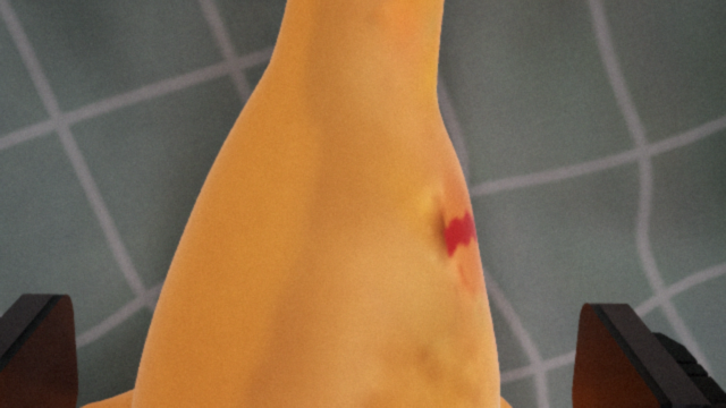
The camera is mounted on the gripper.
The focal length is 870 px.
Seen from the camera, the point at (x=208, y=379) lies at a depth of 0.15 metres.
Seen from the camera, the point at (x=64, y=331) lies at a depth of 0.14 metres.
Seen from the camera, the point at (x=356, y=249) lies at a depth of 0.15 metres.
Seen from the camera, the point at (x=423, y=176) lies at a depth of 0.15 metres.
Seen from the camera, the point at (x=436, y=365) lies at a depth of 0.15 metres.
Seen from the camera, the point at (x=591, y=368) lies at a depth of 0.14 metres.
